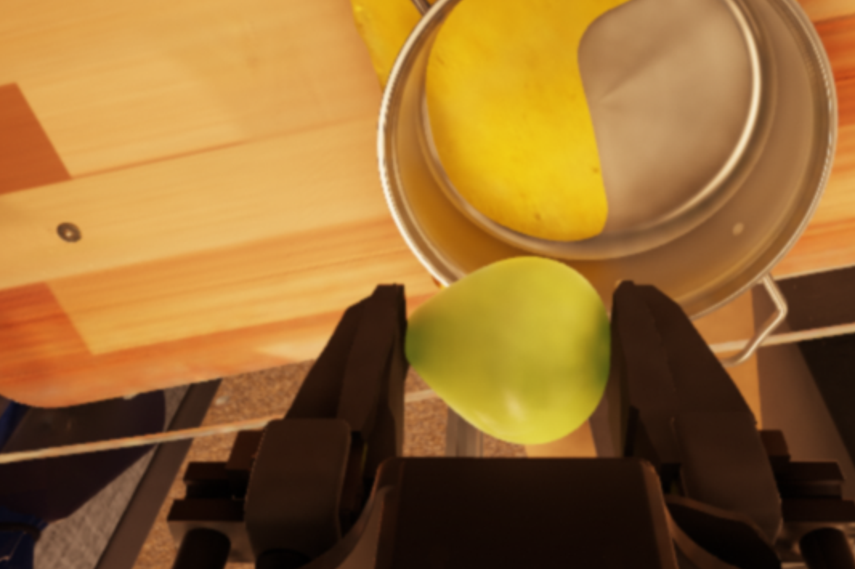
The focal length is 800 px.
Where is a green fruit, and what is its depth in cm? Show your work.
Pixel: (499, 375)
Edge pixels: (456, 282), (590, 415)
Span in pixels = sqrt((590 - 456)**2 + (415 - 282)**2) = 189 px
Actual span ~ 3.4 cm
Depth = focal length * actual span / span in pixels = 800 * 3.4 / 189 = 14.4 cm
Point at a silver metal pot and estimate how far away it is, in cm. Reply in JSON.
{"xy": [701, 186], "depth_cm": 21.1}
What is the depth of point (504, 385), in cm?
13.5
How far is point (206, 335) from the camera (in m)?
0.246
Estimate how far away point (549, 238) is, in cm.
21.8
